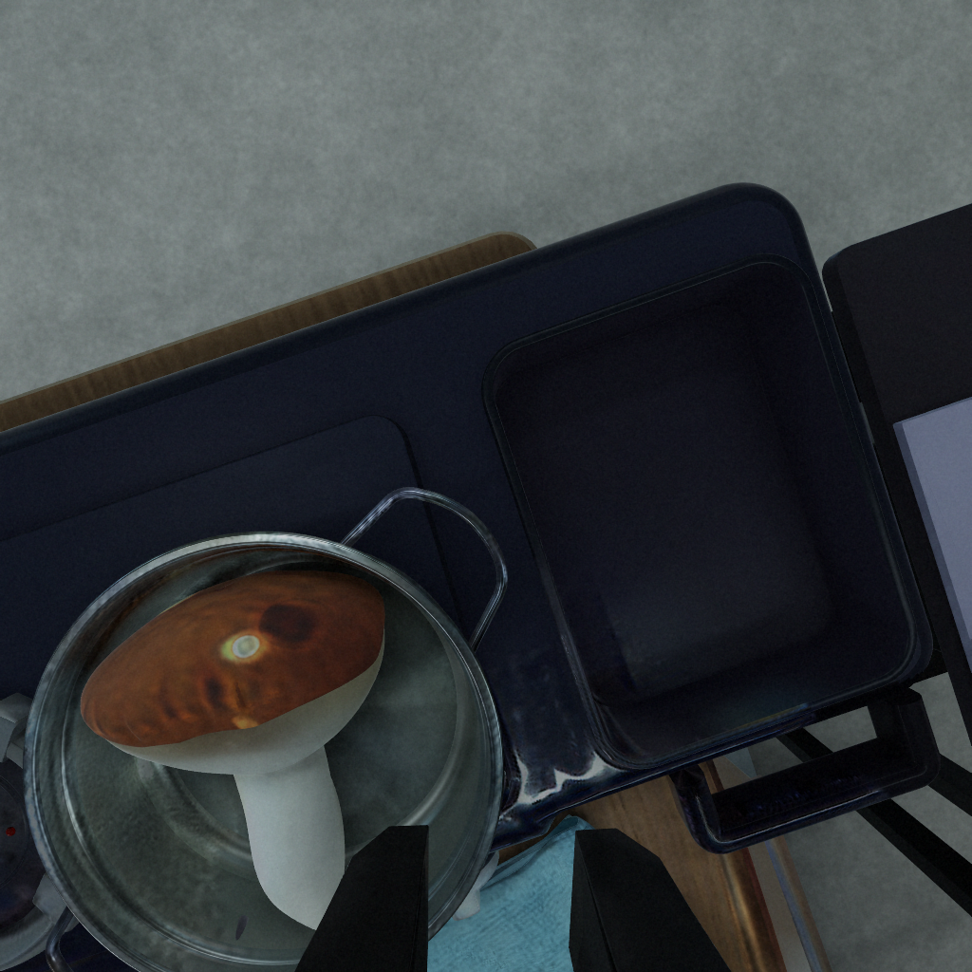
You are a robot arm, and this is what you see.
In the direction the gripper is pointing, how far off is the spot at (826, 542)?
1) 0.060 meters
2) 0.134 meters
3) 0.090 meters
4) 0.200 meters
3) 0.090 meters
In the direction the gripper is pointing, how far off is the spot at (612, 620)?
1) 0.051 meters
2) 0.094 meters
2) 0.094 meters
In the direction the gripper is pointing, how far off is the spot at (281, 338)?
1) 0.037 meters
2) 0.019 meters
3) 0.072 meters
3) 0.072 meters
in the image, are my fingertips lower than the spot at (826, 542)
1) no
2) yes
2) yes
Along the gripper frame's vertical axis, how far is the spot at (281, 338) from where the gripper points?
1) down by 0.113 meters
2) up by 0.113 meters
2) up by 0.113 meters
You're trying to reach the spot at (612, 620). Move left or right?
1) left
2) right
2) right
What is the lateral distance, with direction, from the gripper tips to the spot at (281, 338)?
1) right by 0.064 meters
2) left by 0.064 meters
2) left by 0.064 meters
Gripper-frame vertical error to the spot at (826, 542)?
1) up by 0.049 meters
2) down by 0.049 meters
1) up by 0.049 meters
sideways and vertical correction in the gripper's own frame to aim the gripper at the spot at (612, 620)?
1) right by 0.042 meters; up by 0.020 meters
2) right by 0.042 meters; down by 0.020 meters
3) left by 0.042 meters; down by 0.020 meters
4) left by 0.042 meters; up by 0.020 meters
1) right by 0.042 meters; up by 0.020 meters
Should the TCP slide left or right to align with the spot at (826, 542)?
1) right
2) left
1) right
